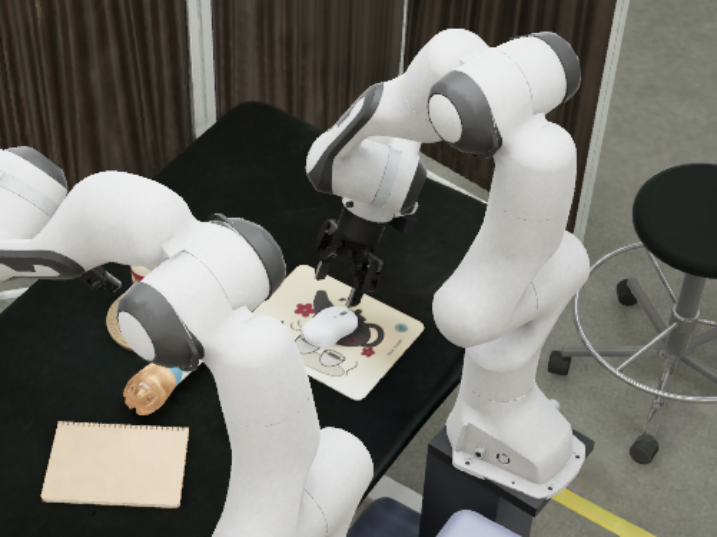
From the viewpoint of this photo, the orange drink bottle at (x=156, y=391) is two hundred fifty centimetres away.
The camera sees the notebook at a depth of two hundred forty-four centimetres.
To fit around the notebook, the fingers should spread twenty-two centimetres.
